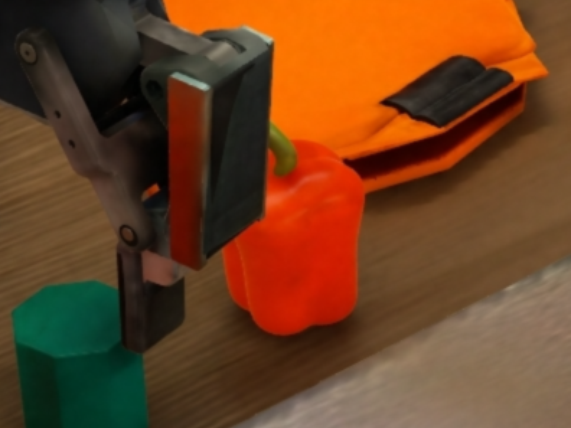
what is distance of point column 172, row 121 to the camera
a: 55 cm
b: 119 cm
Answer: a: 55 cm
Where along the depth axis is the green octagonal block at pixel column 90, row 388, counting from the camera?
a: 26 cm
b: 63 cm
c: 17 cm
d: 40 cm
Answer: b: 63 cm
Guess how far point column 56, row 121 is from the lens.
a: 472 cm
b: 116 cm
c: 57 cm
d: 234 cm
Answer: c: 57 cm
So how far is the green octagonal block at pixel column 90, row 388 from point column 439, row 424?
a: 20 cm
b: 45 cm
Answer: a: 20 cm
Camera distance of point column 100, row 222?
a: 42 cm
b: 246 cm
c: 75 cm
d: 136 cm
Answer: c: 75 cm
What is the distance between the camera and point column 150, row 274?
a: 59 cm
b: 118 cm
Answer: a: 59 cm
